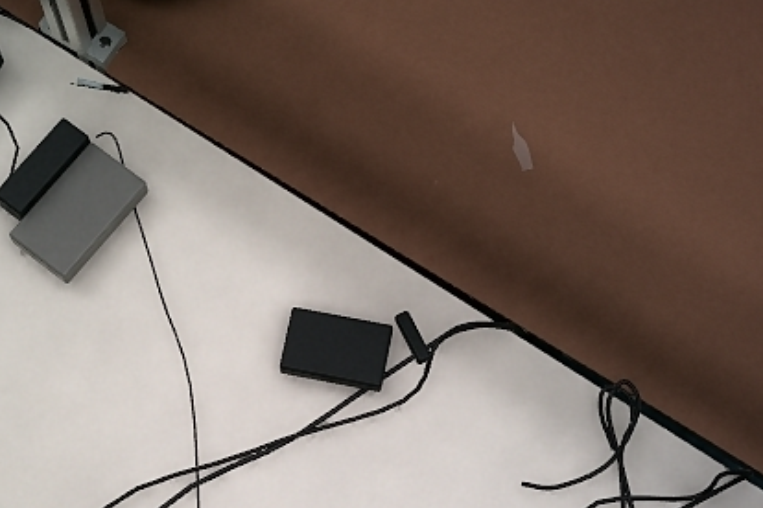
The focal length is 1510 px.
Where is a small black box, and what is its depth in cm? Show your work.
Position in the image: (34, 168)
Edges: (5, 209), (77, 129)
Span in pixels = sqrt((77 - 5)^2 + (209 - 129)^2) = 108 px
Actual span: about 10.2 cm
Depth = focal length * actual span / span in pixels = 1510 * 10.2 / 108 = 142.6 cm
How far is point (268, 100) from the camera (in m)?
1.454
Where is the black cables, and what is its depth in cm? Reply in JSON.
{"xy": [743, 473], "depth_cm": 132.6}
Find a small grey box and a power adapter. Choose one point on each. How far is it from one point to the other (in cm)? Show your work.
Small grey box: pixel (83, 221), depth: about 140.7 cm
Power adapter: pixel (341, 352), depth: about 136.2 cm
Offset in the image plane: about 26.6 cm
Depth offset = 140.7 - 136.2 = 4.5 cm
Total distance = sqrt(offset in the image plane^2 + depth offset^2) = sqrt(26.6^2 + 4.5^2) = 27.0 cm
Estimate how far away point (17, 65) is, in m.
1.484
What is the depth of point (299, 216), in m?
1.424
